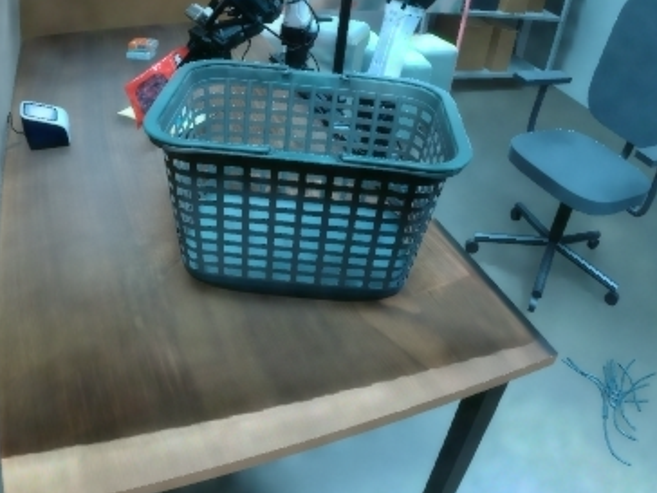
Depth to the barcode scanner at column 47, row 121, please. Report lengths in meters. Approximately 1.184 m
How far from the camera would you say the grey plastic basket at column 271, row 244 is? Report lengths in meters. Approximately 0.859 m
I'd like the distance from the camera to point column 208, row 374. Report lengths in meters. Approximately 0.809 m
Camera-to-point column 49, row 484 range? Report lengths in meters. Approximately 0.640 m
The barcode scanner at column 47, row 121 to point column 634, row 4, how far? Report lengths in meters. Approximately 1.987 m
